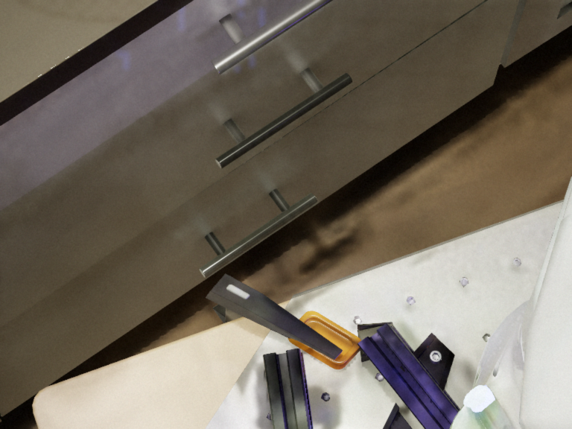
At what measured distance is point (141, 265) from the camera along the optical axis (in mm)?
2079

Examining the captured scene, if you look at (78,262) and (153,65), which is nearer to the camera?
(153,65)

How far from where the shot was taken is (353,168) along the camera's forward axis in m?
2.27

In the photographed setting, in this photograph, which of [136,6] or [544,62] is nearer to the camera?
[136,6]

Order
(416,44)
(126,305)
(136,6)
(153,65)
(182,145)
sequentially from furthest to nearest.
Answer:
(126,305), (416,44), (182,145), (153,65), (136,6)

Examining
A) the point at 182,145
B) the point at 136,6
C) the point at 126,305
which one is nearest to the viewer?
the point at 136,6

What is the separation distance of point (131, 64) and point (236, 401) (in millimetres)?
250

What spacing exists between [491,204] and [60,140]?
34.35 inches

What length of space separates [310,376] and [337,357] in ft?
0.07

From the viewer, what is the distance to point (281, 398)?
4.952ft

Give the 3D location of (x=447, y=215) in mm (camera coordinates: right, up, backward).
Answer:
(170, -1, -2422)

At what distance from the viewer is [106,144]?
1.72 metres

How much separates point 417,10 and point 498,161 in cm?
53.0

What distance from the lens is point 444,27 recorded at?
6.669 ft

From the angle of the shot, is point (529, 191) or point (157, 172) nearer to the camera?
point (157, 172)

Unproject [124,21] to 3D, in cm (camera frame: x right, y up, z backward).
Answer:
(-10.6, 12.7, -150.4)

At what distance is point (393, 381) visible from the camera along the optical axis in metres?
1.51

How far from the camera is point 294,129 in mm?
2013

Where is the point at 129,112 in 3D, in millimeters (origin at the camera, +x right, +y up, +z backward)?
(-115, 74, -1682)

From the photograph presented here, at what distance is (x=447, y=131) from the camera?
2449 millimetres

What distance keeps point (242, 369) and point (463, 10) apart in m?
0.58

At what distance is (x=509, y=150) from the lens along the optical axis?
8.017 feet

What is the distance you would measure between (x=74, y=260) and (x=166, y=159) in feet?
0.46
